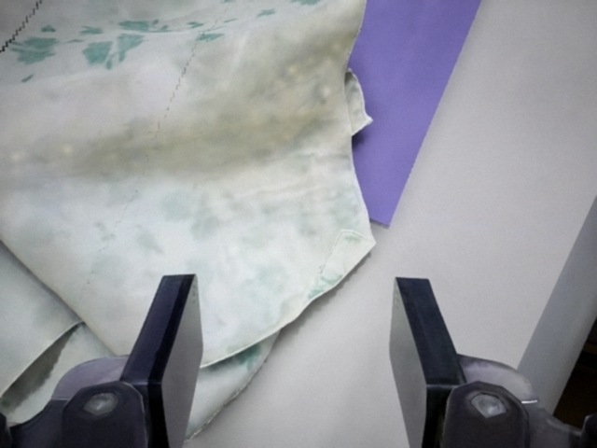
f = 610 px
Given pixel 183,62 and pixel 298,389, the farther one from the lens is pixel 298,389.
Given pixel 322,377 and pixel 283,1, the farther one from the lens is pixel 322,377.
Given pixel 388,215 and pixel 34,177, the farther one from the lens is pixel 388,215.
Looking through the camera, pixel 20,175 is about 21.9 centimeters away.
